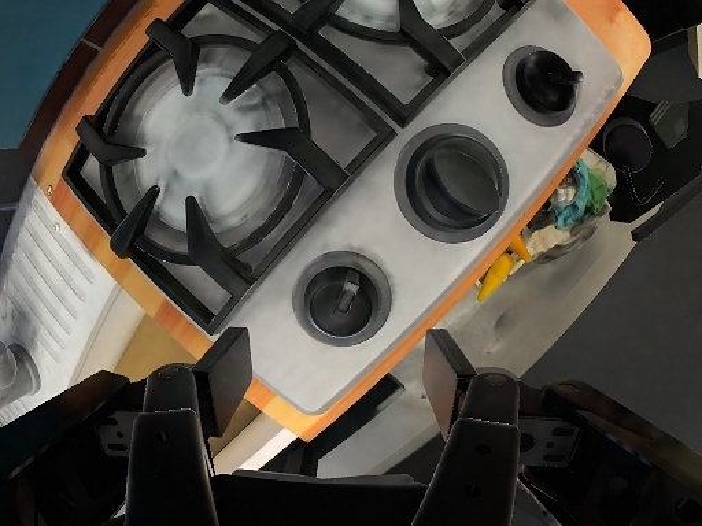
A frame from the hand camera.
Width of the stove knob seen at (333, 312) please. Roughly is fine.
Roughly 4 centimeters.
